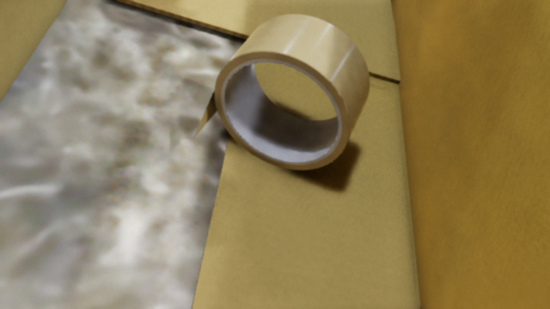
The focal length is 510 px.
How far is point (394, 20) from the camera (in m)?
0.51
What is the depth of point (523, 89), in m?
0.27
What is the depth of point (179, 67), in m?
0.39
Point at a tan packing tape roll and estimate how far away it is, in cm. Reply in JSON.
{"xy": [267, 141], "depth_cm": 35.3}
